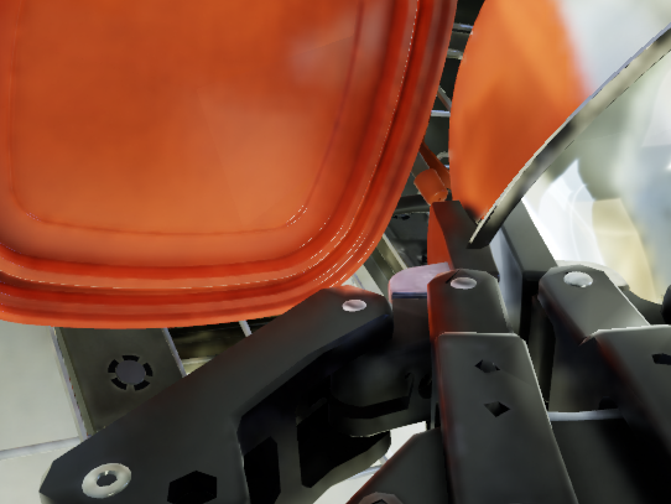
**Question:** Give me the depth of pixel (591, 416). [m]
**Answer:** 0.099 meters from the camera.

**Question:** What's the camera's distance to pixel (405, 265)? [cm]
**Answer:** 47.4 centimeters.

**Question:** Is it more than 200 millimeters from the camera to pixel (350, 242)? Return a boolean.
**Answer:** true

